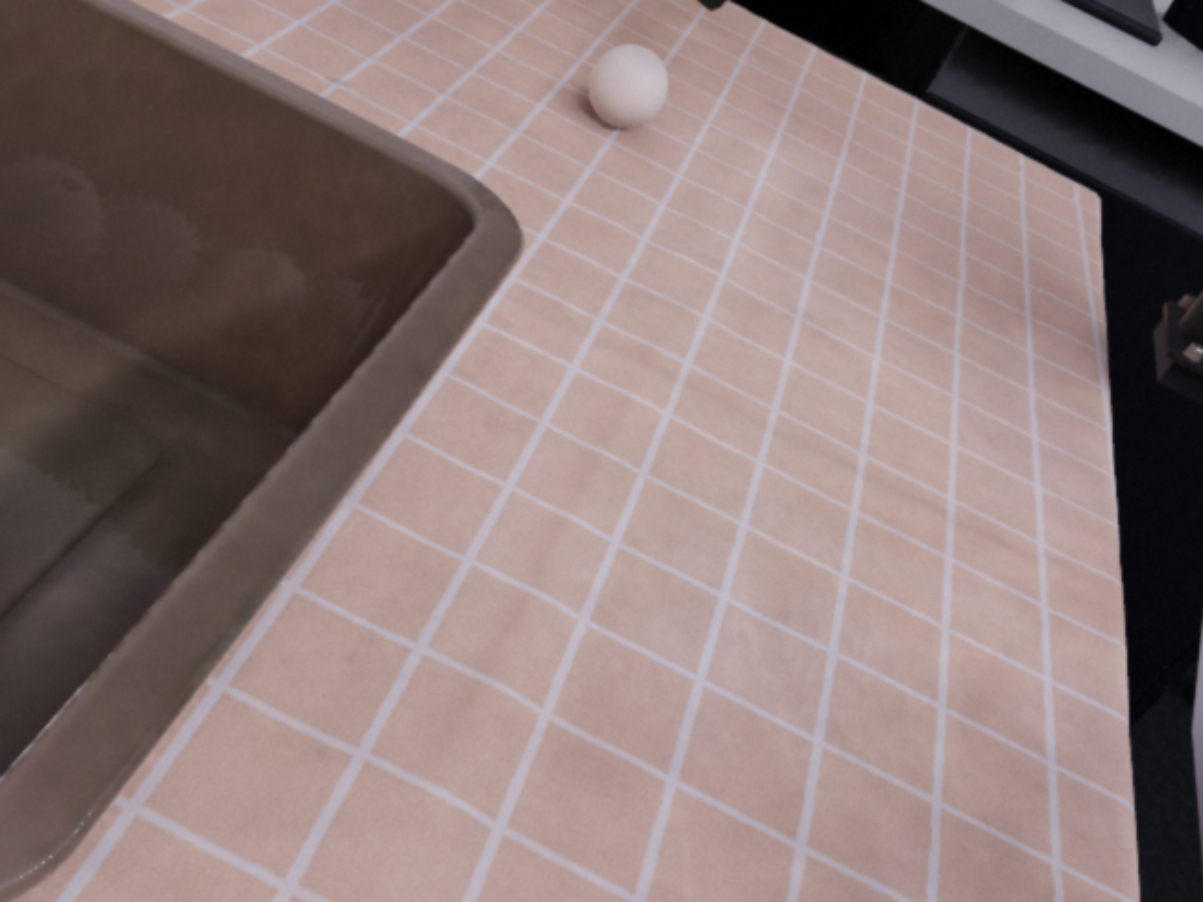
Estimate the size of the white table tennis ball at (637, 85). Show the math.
Real span ≈ 3.9 cm
Edges: (589, 85), (666, 85)
Span in the image = 666 - 589 = 77 px
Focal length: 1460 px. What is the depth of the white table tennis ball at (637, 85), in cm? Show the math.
Depth = focal length × real span / span in the image = 1460 × 3.9 / 77 = 73.9 cm
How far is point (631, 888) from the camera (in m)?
0.368
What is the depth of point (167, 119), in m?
0.424
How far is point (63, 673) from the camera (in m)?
0.349
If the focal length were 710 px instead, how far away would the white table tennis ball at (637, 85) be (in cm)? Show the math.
Depth = focal length × real span / span in the image = 710 × 3.9 / 77 = 36.0 cm
